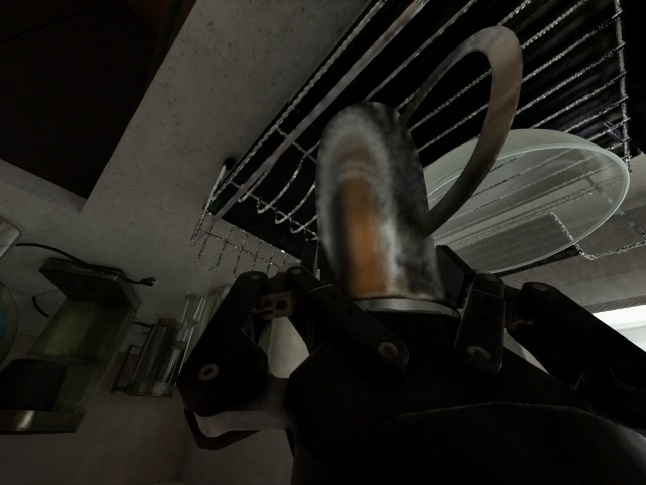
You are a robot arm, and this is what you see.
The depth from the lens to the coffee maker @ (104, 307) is 0.70 meters.
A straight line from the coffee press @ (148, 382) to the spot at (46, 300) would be 0.44 meters long.
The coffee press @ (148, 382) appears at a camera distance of 0.79 meters.
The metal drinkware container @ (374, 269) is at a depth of 0.11 meters.
